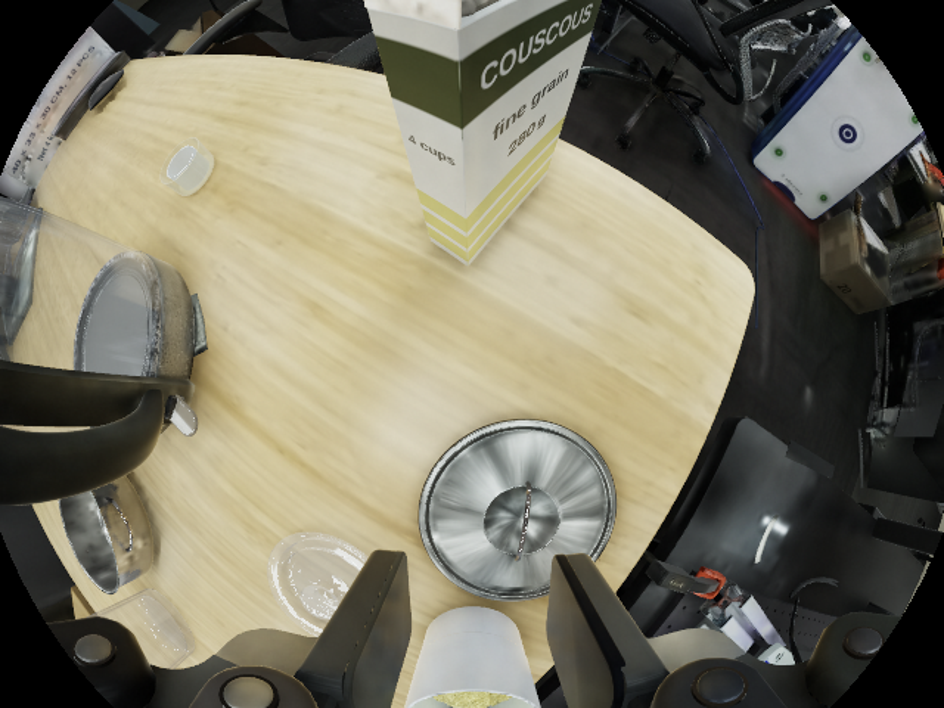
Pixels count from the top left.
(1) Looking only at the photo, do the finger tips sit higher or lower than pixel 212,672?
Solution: higher
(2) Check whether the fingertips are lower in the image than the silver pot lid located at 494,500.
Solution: yes
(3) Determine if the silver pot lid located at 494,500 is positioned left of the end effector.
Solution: no
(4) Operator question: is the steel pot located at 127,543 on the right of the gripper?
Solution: no
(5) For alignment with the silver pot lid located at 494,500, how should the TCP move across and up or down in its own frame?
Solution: right: 1.2 centimeters / down: 2.2 centimeters
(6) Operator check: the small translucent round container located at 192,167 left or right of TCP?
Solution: left
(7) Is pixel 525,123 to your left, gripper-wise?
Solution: no
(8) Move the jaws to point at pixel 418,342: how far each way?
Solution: left: 3.3 centimeters / up: 7.0 centimeters
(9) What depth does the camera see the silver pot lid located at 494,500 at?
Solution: 18.6 centimeters
